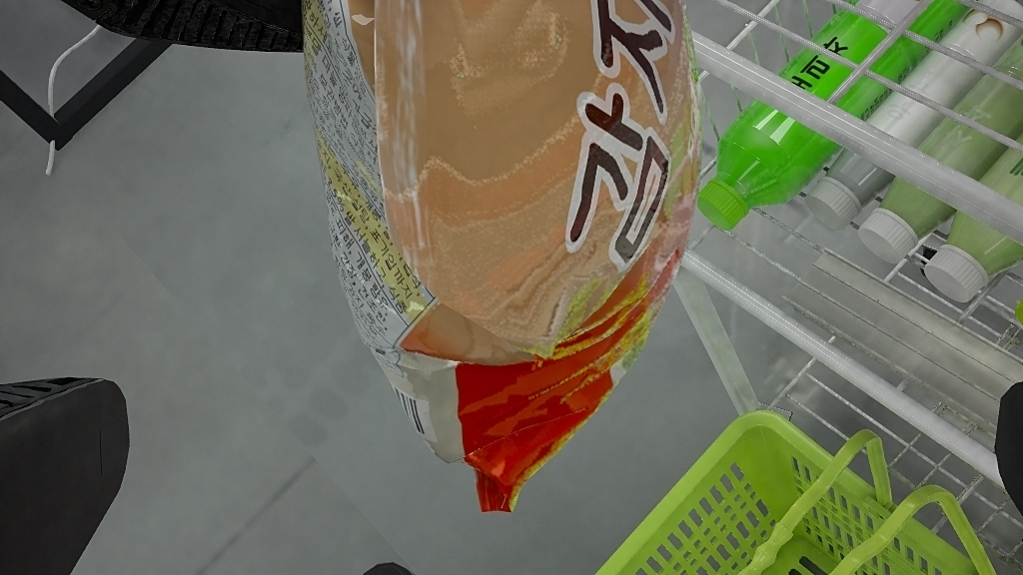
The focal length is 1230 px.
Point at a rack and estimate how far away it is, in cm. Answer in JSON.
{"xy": [981, 364], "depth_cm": 68.2}
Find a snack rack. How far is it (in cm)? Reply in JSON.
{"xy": [1001, 216], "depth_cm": 43.5}
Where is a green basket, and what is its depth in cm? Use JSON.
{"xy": [759, 461], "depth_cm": 96.4}
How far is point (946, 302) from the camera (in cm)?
100.3
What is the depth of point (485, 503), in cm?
33.3
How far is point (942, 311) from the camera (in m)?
1.116
